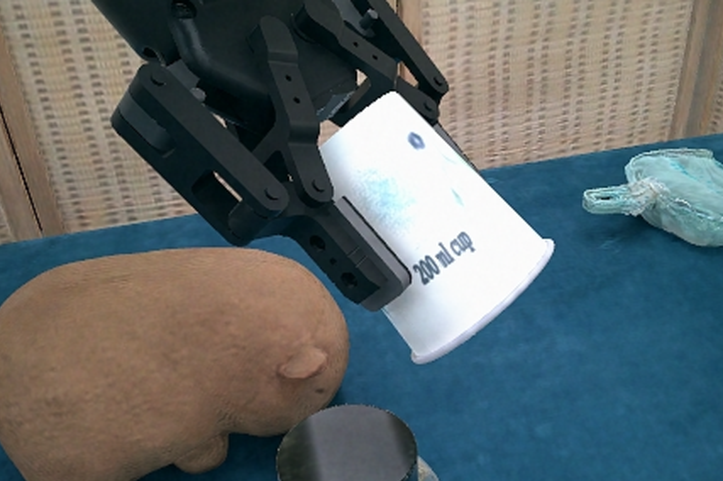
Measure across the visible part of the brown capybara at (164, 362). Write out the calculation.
Actual size ≈ 13.1 cm
Edges: (144, 252), (184, 470)
Size in the image = sqrt((184 - 144)^2 + (470 - 252)^2) = 222 px
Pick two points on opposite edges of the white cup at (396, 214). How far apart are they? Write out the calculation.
Actual size ≈ 8.2 cm
Edges: (325, 143), (497, 315)
Size in the image = sqrt((497 - 325)^2 + (315 - 143)^2) = 243 px
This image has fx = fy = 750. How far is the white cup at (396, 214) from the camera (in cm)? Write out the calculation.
Distance = focal length * actual size / size in the image = 750 * 8.2 / 243 = 25.3 cm
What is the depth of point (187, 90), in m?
0.230
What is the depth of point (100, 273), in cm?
43.3
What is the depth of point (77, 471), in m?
0.411
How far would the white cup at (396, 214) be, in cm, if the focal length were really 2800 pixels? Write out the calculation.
Distance = focal length * actual size / size in the image = 2800 * 8.2 / 243 = 94.5 cm
